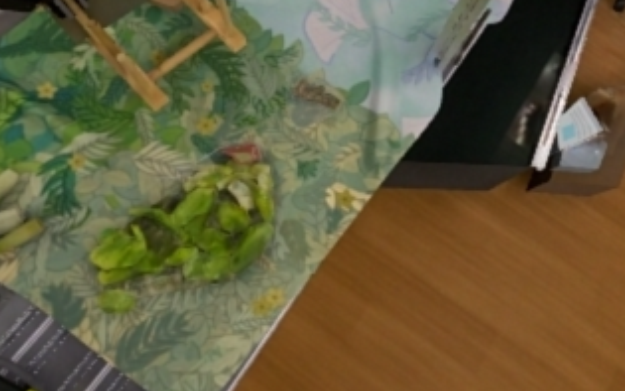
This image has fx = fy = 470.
**Please tell me the depth of the wooden rack at column 100, row 34 as seen from the camera.**
approximately 0.480 metres

**What's the distance to point column 312, row 326 from the camera position?**
approximately 1.294 metres

**Depth estimate for point column 445, row 390, please.**
approximately 1.266 metres

**From where this photo was taken, how far away is point column 203, row 84?**
approximately 0.615 metres

**Estimate how far from the lens point column 397, row 60 is.**
approximately 0.610 metres

**Next, the distance between the wooden rack at column 100, row 34 and point column 312, row 326.**
approximately 0.973 metres

